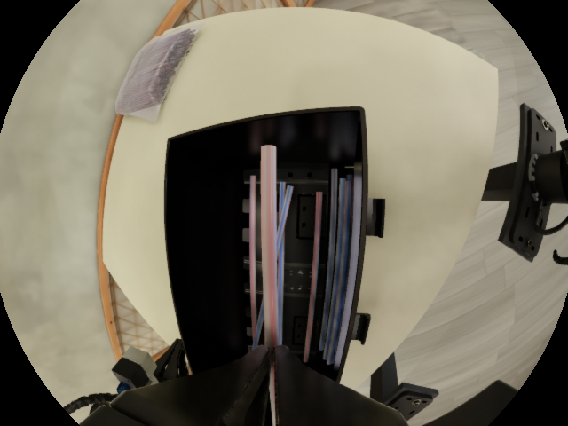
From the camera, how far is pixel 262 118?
3.41 inches

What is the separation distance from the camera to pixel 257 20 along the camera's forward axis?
0.834 feet

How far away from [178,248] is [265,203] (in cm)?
8.7

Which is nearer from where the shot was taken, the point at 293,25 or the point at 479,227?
the point at 293,25

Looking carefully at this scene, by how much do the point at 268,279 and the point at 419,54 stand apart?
327 millimetres

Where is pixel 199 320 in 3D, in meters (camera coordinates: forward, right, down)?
(0.138, -0.068, 0.087)

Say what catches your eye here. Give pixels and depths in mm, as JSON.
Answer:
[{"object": "pink-striped straw", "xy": [265, 150], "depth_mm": 71}, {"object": "translucent plastic bag", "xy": [147, 91], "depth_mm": 297}, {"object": "blue-striped drinking straw", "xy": [330, 315], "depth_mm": 176}]

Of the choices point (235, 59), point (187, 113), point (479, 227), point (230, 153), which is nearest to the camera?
point (230, 153)

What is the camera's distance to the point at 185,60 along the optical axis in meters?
0.317

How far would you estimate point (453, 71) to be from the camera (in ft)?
0.523

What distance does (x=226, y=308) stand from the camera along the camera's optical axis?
17.2 centimetres

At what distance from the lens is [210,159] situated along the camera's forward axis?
0.488ft

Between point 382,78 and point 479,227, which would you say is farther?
point 479,227

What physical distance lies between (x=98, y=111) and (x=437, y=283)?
2.737ft

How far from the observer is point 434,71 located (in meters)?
0.171

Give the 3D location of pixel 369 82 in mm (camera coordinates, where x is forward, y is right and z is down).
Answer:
(207, 110, -168)

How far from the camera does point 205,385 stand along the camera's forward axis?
2.9 cm

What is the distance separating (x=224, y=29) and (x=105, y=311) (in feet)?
3.461
